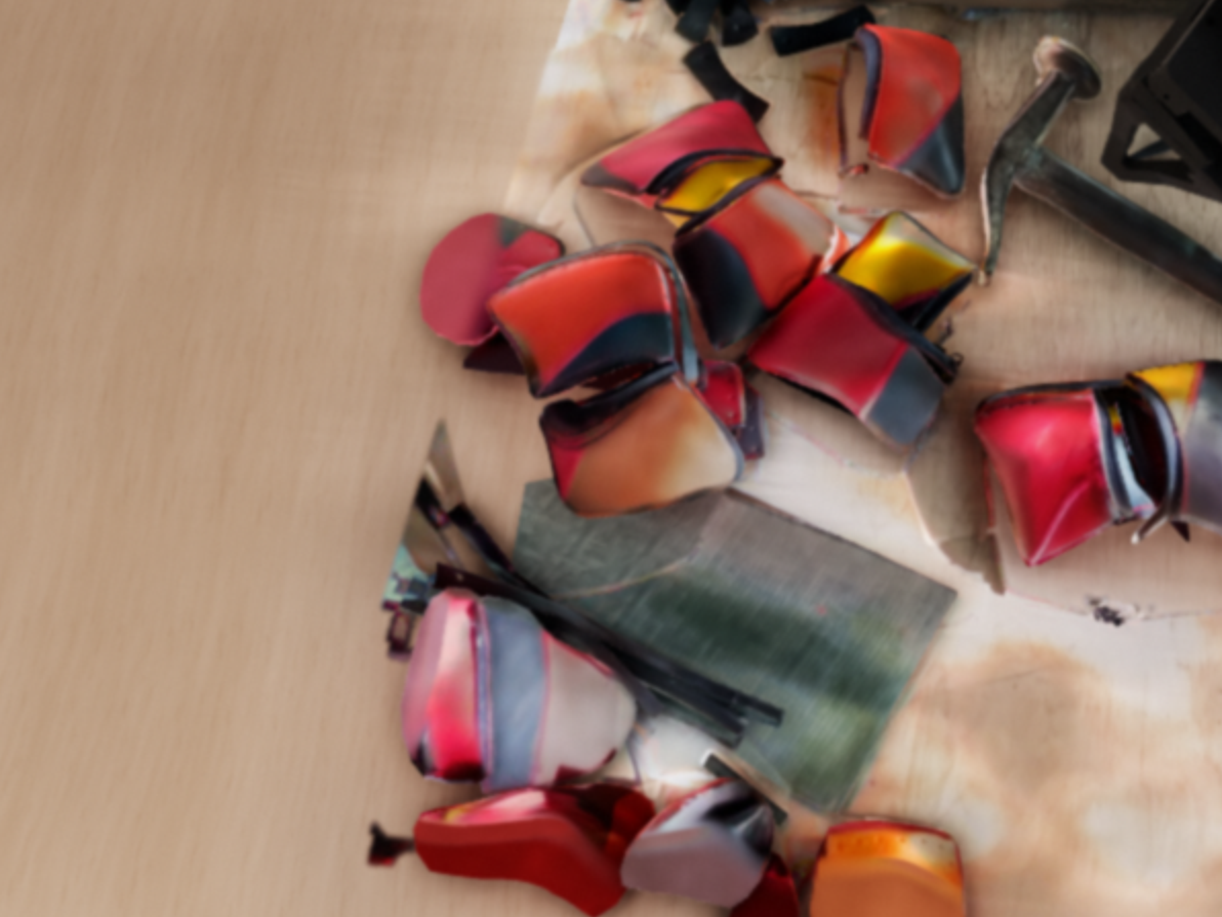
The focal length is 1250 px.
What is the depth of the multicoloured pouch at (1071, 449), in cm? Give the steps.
Actual size ~ 8.2 cm
Edge pixels: (1047, 383), (1101, 531)
Size in pixels = sqrt((1101 - 1047)**2 + (531 - 383)**2) = 158 px
Distance from the camera = focal length * actual size / size in pixels = 1250 * 8.2 / 158 = 64.9 cm
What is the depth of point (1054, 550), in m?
0.608
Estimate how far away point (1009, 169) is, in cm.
66.8
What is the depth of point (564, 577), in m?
0.660
